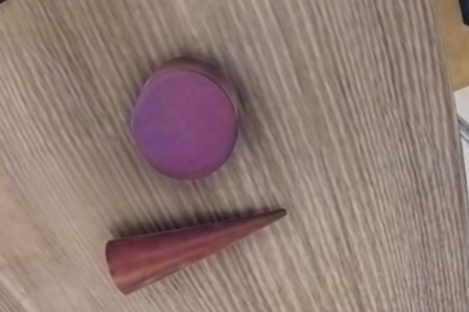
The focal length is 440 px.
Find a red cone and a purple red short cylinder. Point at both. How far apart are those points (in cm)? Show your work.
Red cone: at (129, 274), depth ~ 16.4 cm
Purple red short cylinder: at (180, 133), depth ~ 14.6 cm
Gap in the image plane ~ 6.3 cm
Depth gap = 16.4 - 14.6 = 1.8 cm
Total distance = sqrt(gap in the image plane**2 + depth gap**2) = sqrt(6.3**2 + 1.8**2) = 6.6 cm
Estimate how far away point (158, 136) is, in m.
0.146
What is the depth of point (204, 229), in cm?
17.2
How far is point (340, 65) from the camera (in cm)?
15.5
